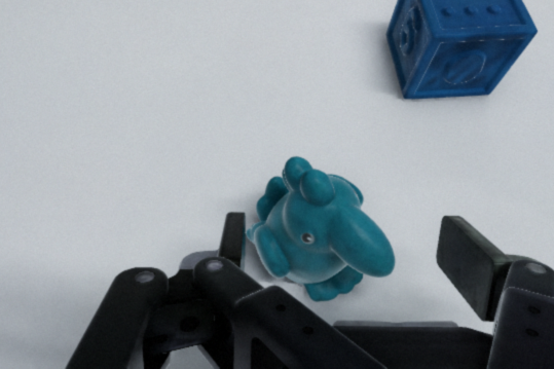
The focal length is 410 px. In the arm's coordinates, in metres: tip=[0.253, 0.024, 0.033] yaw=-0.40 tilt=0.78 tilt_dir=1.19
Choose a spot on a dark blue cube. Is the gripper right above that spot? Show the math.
Dark blue cube: at (483, 11)
Where the gripper would land: (323, 251)
Error right in the image ≈ 0.084 m
Error up in the image ≈ 0.114 m
Image right, in the arm's axes = (cos(yaw), sin(yaw)) = (cos(-0.40), sin(-0.40)) = (0.921, -0.389)
Image up, in the arm's axes = (-sin(yaw), cos(yaw)) = (0.389, 0.921)
Move = error right × image right + error up × image up = 0.084 × (0.921, -0.389) + 0.114 × (0.389, 0.921) = (0.122, 0.072) m
New position = tip + move = (0.253, 0.024) + (0.122, 0.072) = (0.375, 0.096) m
Distance to move = √(0.122² + 0.072²) = 0.142 m
Lined up (within 0.02 m)? 0.142 ≥ 0.02, so no
